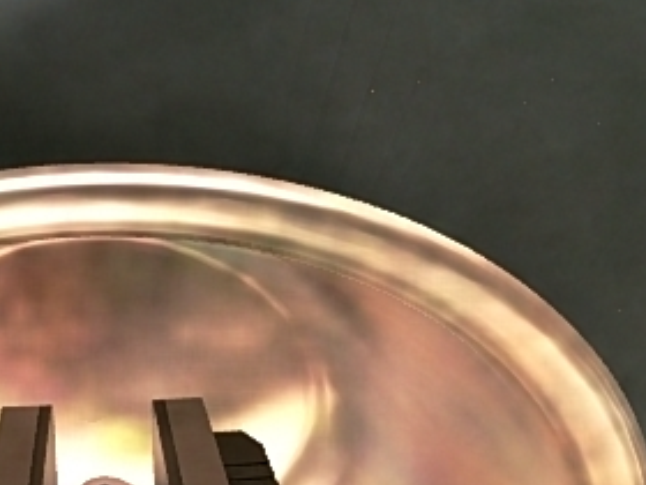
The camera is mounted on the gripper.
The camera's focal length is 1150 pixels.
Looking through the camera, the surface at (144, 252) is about 15.9 centimetres away.
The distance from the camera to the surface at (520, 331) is 12.1 centimetres.
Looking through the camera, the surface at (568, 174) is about 16.7 centimetres away.
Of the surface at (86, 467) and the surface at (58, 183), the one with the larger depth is the surface at (86, 467).
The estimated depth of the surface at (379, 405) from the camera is 17.3 centimetres.
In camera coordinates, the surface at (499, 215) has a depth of 16.8 centimetres.
